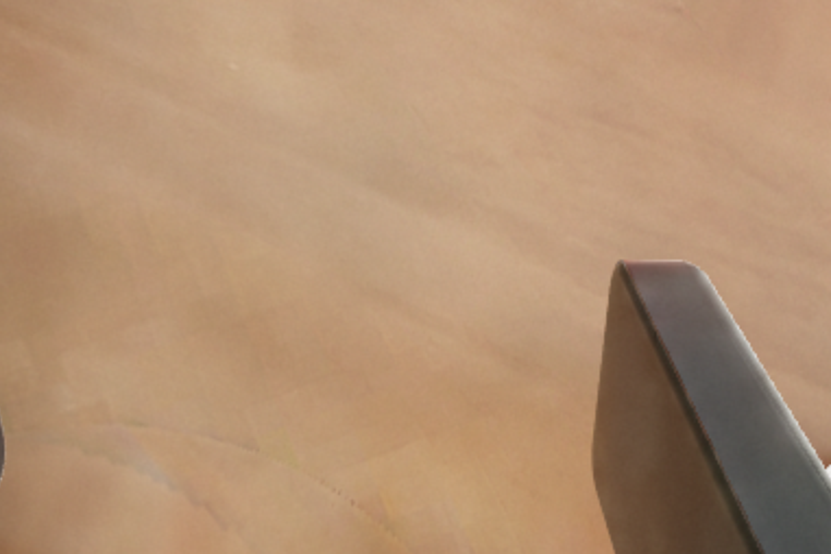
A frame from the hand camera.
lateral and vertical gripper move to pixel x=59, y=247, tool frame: 2.4 in to the left and 2.1 in down
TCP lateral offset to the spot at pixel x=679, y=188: 2.9 in to the right
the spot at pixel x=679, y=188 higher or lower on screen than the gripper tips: higher
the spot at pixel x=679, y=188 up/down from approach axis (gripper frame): 1.9 in down
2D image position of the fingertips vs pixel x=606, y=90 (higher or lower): lower
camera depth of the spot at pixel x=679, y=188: 9.2 in
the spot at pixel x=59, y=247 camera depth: 8.5 in
